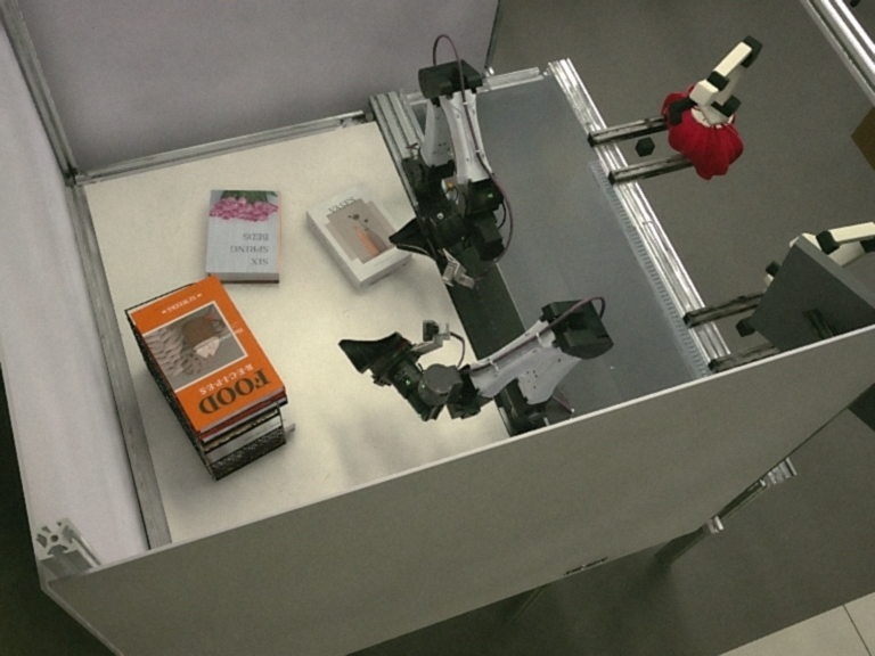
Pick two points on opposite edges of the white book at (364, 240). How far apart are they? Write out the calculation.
Real size ≈ 22.5 cm
Edge pixels: (332, 197), (390, 274)
Size in the image = √((390 - 332)² + (274 - 197)²) = 96 px
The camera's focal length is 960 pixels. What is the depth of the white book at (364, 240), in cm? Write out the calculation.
Distance from the camera = focal length · real size / size in the image = 960 · 22.5 / 96 = 225.0 cm
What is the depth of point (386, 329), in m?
2.100
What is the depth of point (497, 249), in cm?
198.4
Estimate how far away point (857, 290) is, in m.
1.372
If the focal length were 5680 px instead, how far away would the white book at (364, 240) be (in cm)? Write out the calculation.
Distance from the camera = focal length · real size / size in the image = 5680 · 22.5 / 96 = 1331.2 cm
